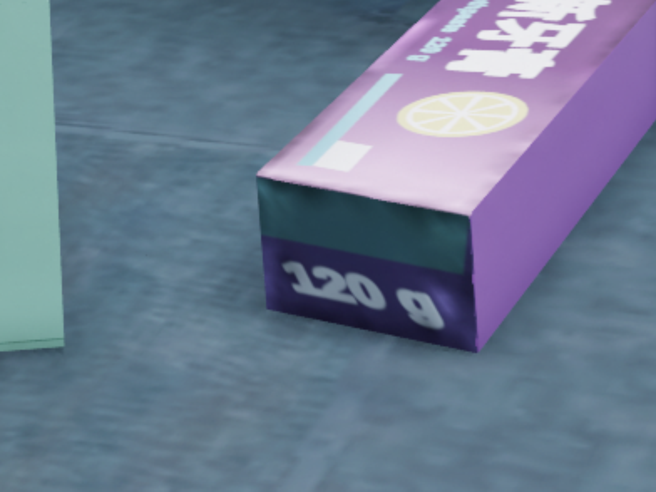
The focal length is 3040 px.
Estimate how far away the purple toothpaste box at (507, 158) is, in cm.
80.4
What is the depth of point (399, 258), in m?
0.749
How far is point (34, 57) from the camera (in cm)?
73.0
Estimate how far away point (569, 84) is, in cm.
80.6
